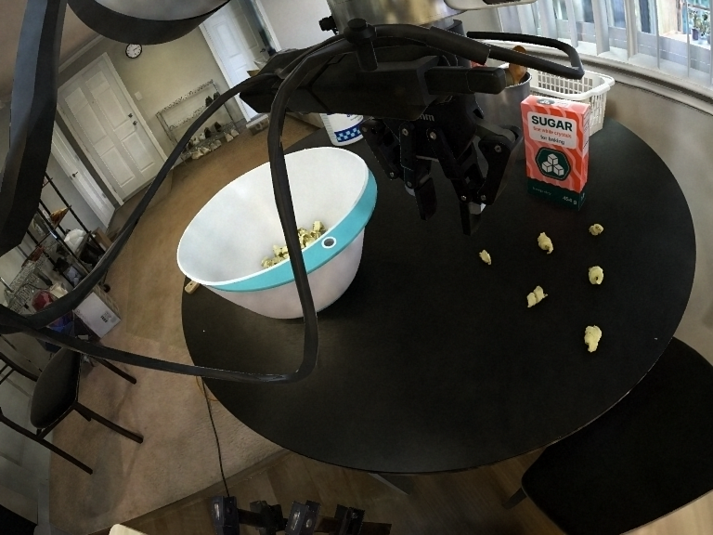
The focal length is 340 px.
### how much behind the spot at column 413, row 158 is the spot at column 388, row 252
approximately 27.7 cm

### How far is the sugar carton at column 555, row 154 from me, looking through this camera?
approximately 42.9 cm

### More than 20 cm between the camera and the spot at column 593, row 521? (Y/N)
Y

### What distance separates the spot at column 550, row 221 from the camera?
approximately 46.6 cm

### Give me the range from the camera to the spot at column 394, row 399.
approximately 36.3 cm

### Where along the depth axis is the spot at column 481, row 421, counting from the camera?
approximately 31.2 cm

### Checking: how far is the spot at column 356, row 193 from my camera right now?
approximately 48.7 cm

### In three-dimensional space, how far apart are the sugar carton at column 555, row 154 and the spot at column 413, row 158?
approximately 31.1 cm

